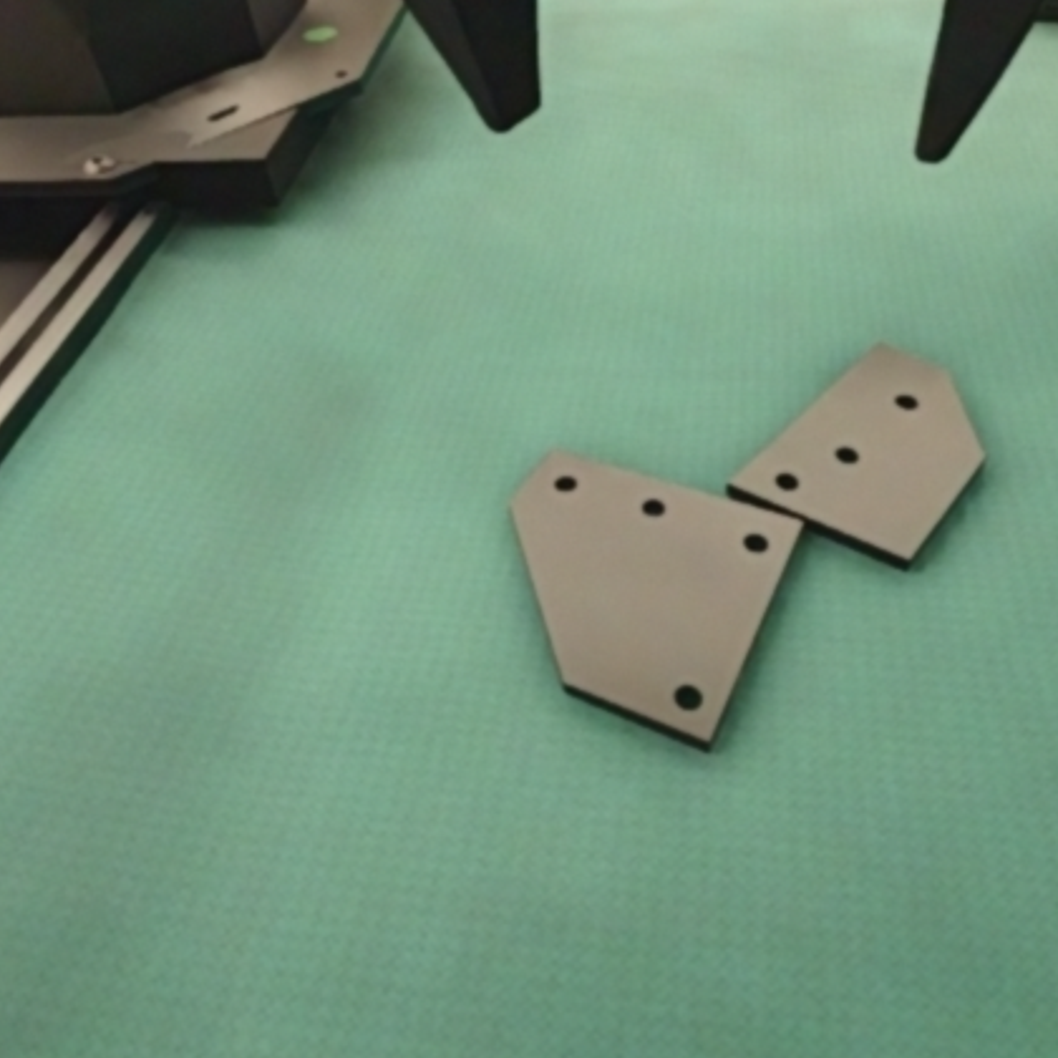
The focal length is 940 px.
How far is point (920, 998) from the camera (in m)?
0.132
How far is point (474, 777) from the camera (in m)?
0.161
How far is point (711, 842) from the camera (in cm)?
15.0
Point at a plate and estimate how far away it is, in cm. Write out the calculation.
Position in the image: (678, 636)
Opposite edges: (516, 537), (757, 639)
Size in pixels = √((757 − 516)² + (639 − 537)²) = 262 px
Physical size ≈ 5.2 cm
Distance = focal length × physical size ÷ size in pixels = 940 × 5.2 ÷ 262 = 18.7 cm
